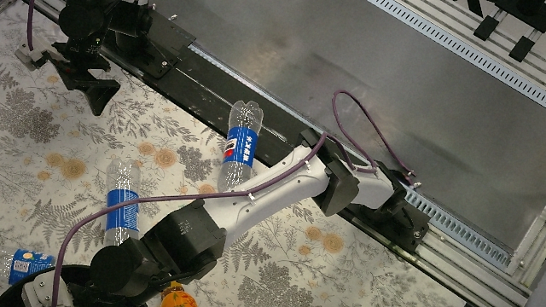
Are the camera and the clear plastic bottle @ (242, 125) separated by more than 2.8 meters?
No
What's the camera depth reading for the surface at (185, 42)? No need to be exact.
Approximately 1.7 meters
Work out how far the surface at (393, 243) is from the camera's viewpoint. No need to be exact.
Approximately 1.5 meters
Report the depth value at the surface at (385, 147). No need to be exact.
Approximately 1.6 meters
